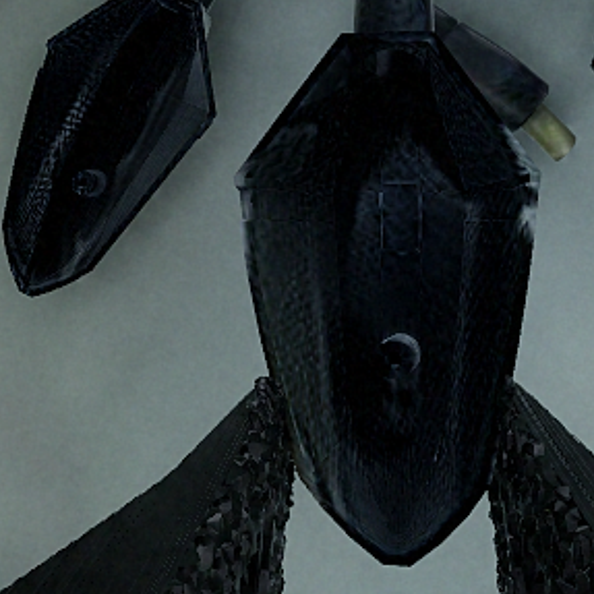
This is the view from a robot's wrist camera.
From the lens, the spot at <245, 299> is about 16.3 cm away.
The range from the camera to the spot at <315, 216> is 10.7 cm.
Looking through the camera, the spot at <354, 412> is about 10.5 cm away.
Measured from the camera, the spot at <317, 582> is 17.0 cm away.
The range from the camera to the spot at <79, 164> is 15.9 cm.
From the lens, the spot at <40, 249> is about 15.5 cm away.
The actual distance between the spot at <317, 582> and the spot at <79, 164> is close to 13.6 cm.
